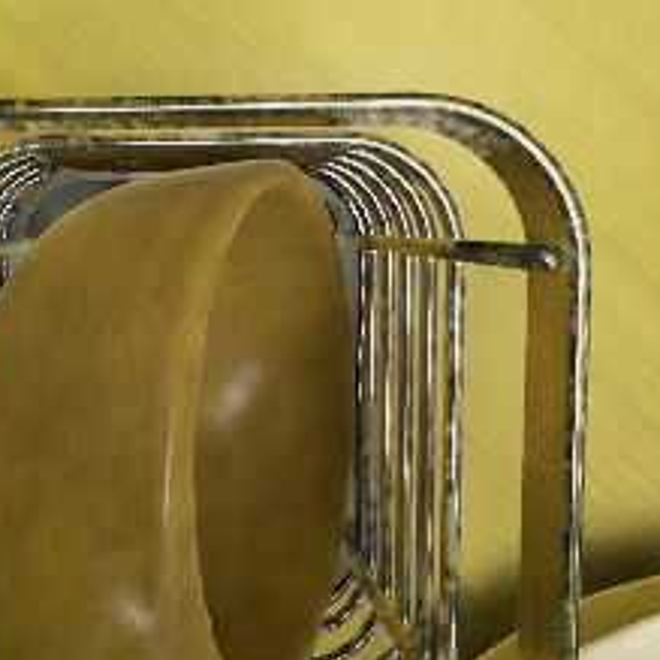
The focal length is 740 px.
What's the camera's distance to the brown wooden spoon @ (224, 528)? Use centimeters. Return JSON.
=> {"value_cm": 14.9}
What distance separates point (263, 583) from the camera? Use centimeters. Return JSON.
=> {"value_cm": 14.2}
What's the camera depth reading for point (221, 643)? Use centimeters. Return JSON.
=> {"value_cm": 12.5}
Range to point (525, 10)? Use centimeters. Return JSON.
=> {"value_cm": 18.3}
